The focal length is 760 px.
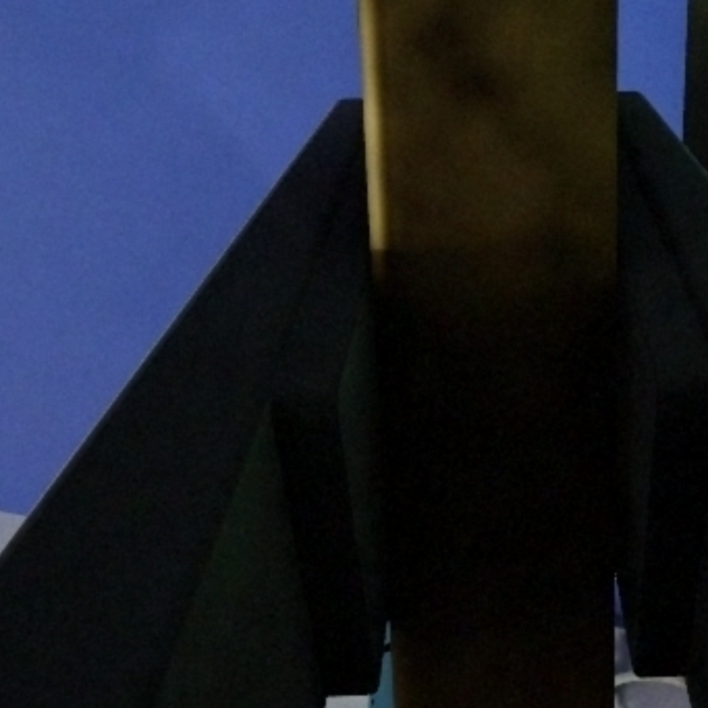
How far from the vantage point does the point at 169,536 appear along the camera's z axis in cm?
3.1

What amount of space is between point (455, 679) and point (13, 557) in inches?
1.26

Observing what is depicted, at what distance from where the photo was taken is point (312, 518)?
0.137 ft

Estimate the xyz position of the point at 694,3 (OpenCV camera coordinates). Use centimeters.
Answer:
(17.4, -17.9, 34.2)

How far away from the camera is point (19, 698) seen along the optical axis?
0.03 meters

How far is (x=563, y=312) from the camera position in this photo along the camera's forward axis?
0.04 meters

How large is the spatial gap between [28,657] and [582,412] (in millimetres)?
29

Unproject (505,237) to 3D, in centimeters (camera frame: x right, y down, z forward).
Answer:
(0.9, -0.7, 4.3)

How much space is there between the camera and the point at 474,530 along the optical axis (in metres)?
0.05

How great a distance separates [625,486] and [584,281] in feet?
0.04

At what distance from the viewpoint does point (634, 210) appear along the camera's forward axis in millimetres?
48

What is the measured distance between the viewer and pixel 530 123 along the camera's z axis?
0.131ft

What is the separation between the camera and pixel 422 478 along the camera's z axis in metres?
0.05

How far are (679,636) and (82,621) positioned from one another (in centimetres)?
3.2

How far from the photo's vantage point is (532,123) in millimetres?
40

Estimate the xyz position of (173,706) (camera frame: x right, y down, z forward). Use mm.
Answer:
(-5, 11, 29)
